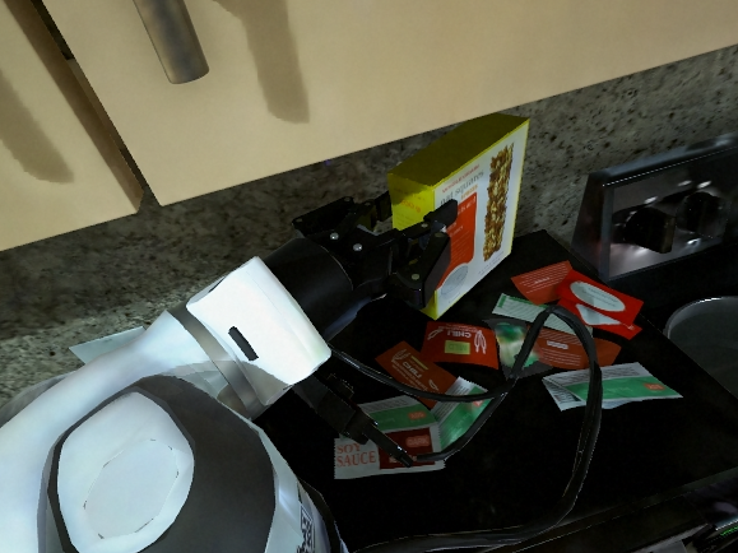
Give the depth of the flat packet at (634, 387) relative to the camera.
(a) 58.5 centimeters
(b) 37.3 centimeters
b
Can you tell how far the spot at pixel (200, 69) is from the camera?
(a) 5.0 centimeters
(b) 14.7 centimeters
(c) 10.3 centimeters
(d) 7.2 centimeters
c
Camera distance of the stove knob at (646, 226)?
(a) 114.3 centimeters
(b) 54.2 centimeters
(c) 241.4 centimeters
b
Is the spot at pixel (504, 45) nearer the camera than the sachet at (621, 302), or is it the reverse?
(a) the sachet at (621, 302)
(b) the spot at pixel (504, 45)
b
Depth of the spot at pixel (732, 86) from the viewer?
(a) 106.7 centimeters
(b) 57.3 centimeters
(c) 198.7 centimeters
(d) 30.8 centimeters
b
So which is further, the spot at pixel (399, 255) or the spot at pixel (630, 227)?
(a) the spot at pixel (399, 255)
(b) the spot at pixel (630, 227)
b
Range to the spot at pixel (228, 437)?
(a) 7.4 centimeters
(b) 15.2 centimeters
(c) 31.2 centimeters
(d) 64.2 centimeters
b
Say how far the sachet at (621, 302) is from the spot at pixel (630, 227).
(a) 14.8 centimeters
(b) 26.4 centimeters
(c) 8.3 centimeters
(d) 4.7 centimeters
a
